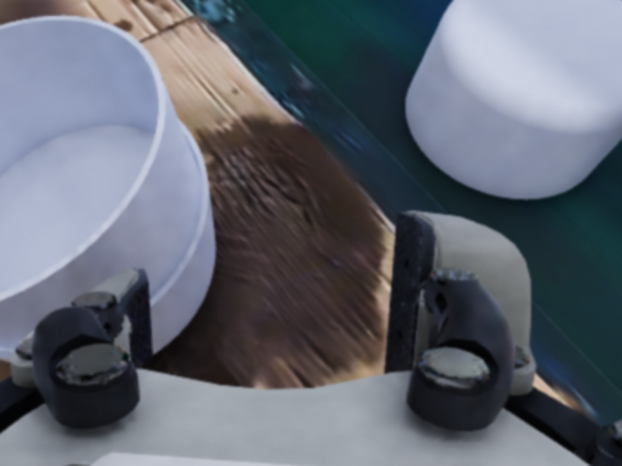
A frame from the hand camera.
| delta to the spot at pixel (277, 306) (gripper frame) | 0.8 centimeters right, 7.7 centimeters down, 15.7 centimeters forward. |
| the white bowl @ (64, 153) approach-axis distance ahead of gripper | 18.1 centimeters. |
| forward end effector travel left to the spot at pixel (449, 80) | 21.7 centimeters. |
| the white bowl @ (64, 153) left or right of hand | Left. |
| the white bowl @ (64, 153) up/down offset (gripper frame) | 2.0 centimeters up. |
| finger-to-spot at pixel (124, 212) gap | 7.2 centimeters. |
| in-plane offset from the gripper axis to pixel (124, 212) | 5.4 centimeters left, 1.2 centimeters up. |
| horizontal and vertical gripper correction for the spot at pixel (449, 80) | 12.6 centimeters right, 6.6 centimeters up. |
